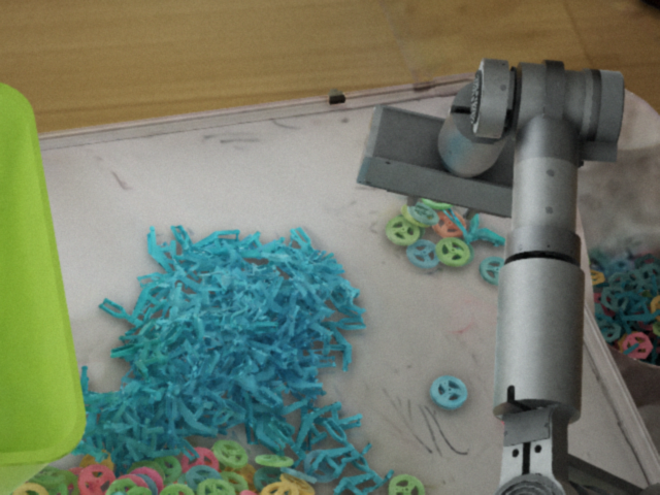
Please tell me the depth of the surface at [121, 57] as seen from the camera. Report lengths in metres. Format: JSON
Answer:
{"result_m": 2.84}
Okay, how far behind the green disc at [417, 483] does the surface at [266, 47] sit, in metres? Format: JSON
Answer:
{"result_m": 0.93}
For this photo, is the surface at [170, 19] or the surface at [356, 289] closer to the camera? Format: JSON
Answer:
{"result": "surface at [356, 289]"}
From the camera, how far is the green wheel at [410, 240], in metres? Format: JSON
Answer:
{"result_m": 2.11}
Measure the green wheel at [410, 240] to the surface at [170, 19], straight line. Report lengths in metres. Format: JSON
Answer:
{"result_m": 0.86}
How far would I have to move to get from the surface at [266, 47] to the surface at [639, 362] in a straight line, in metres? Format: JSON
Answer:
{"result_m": 0.80}
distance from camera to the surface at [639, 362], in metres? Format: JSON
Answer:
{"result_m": 2.27}
